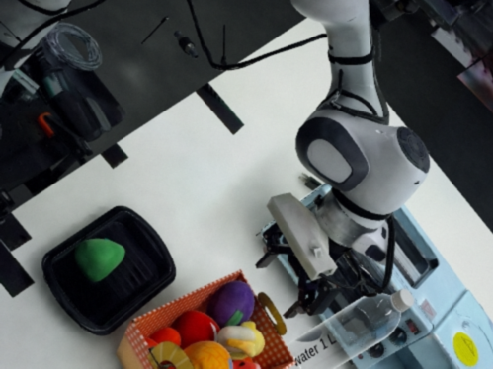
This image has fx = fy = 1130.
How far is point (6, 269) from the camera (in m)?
1.658
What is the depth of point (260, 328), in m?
1.848
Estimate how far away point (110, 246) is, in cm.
172.7
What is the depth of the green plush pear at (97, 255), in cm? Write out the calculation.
Physical span ~ 6.7 cm
Endpoints: (81, 272), (112, 240)
Apparent span = sqrt((112 - 81)**2 + (272 - 240)**2) = 45 px
Distance = focal length * physical span / apparent span = 1130 * 6.7 / 45 = 168.2 cm
